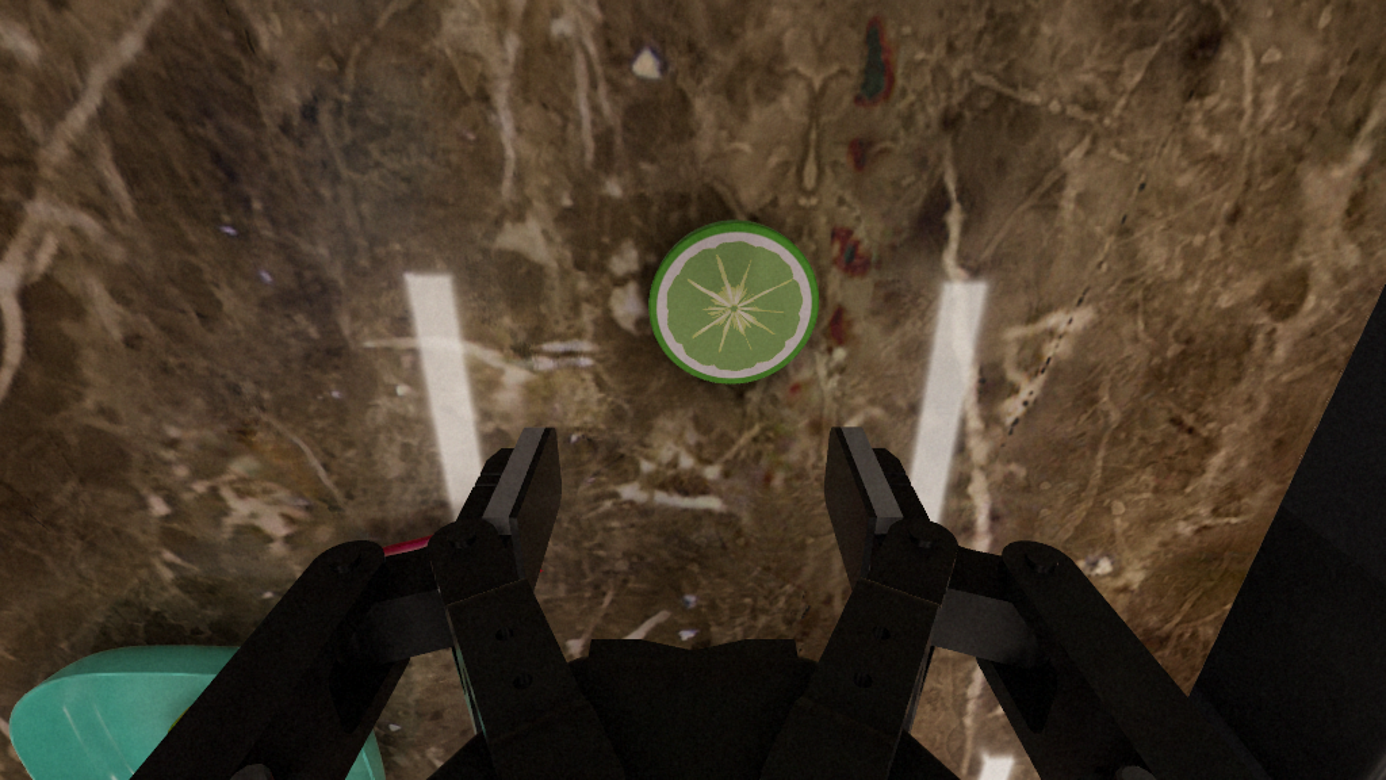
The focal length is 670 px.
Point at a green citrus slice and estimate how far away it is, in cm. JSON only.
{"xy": [719, 310], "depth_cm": 19.8}
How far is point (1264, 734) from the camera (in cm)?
57.1
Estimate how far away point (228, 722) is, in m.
0.087
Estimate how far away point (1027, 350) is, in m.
0.215
